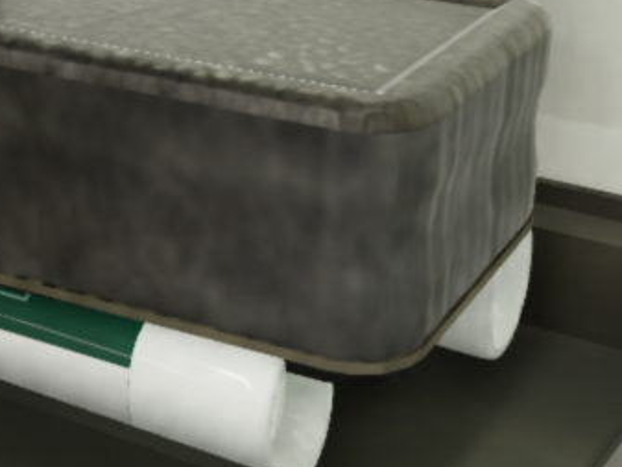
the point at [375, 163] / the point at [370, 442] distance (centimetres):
5
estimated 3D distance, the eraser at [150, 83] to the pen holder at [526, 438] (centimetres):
6
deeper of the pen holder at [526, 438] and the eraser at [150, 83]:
pen holder
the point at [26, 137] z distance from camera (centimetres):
14
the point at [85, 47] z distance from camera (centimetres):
14
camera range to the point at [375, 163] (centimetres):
13
